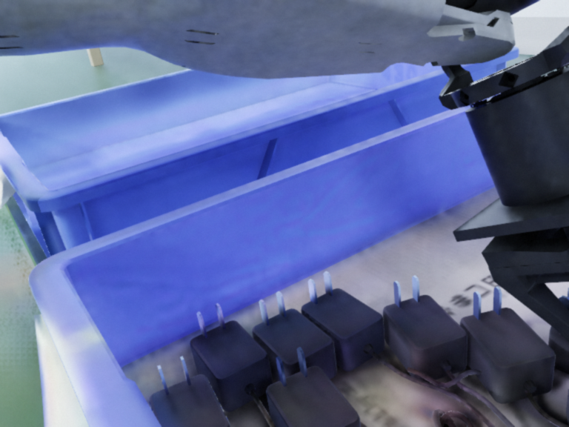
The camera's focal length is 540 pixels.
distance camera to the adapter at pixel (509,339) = 295 mm
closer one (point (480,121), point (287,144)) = Point (480,121)
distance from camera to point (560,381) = 298 mm
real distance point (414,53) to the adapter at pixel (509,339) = 163 mm
